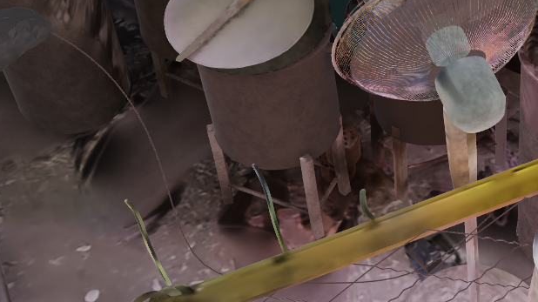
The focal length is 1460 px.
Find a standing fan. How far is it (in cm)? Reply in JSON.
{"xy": [454, 45], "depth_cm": 326.3}
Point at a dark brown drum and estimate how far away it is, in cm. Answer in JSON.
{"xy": [282, 132], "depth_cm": 401.7}
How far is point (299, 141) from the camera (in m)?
4.07
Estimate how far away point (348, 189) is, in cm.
445.7
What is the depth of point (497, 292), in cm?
412.8
